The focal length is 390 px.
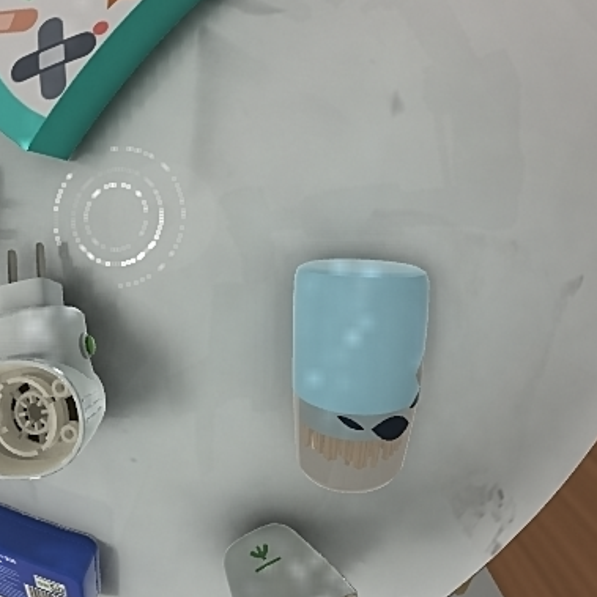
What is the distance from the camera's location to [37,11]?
88mm

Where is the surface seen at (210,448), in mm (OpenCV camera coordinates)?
(-38, 64, 157)

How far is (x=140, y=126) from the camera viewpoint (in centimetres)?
12.9

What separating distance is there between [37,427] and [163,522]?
92mm

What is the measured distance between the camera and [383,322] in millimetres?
107

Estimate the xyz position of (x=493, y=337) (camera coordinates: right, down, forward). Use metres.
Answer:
(0.088, 0.016, 0.161)

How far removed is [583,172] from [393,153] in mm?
103

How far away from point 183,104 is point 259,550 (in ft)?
0.60

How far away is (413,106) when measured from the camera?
0.14 metres

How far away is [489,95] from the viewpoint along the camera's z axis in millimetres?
139

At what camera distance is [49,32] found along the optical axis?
0.296ft

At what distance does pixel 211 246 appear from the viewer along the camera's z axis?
141mm

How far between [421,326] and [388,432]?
3.4 centimetres

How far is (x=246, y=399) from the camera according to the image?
0.15 meters

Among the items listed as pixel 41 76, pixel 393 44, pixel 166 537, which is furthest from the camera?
pixel 166 537

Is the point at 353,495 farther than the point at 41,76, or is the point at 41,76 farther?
the point at 353,495

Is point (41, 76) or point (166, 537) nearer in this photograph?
point (41, 76)

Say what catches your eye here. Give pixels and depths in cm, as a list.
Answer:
- teal white bandage box (77, 49): 9.3 cm
- light blue toothpick holder (361, 315): 10.6 cm
- blue box (40, 559): 13.2 cm
